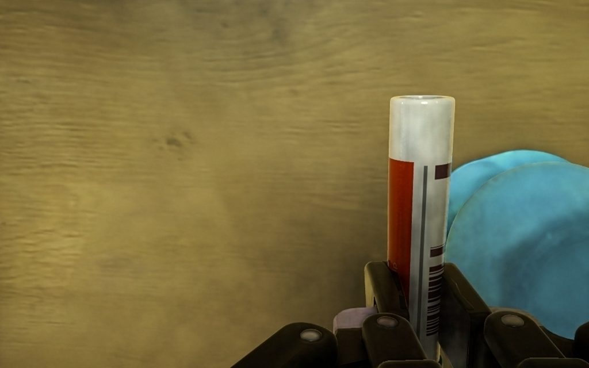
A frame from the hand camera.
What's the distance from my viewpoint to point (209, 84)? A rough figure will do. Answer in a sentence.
That's 28 centimetres.
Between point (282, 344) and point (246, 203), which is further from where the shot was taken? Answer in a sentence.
My answer is point (246, 203).
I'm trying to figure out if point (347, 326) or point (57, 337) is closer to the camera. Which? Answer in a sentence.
The closer one is point (347, 326).
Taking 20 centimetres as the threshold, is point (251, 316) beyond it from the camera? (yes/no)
yes
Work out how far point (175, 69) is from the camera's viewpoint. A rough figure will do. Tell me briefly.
28 centimetres from the camera.
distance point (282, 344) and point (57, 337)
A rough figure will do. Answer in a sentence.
I'd say 26 centimetres.
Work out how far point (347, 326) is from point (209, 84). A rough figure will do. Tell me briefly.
Looks like 18 centimetres.
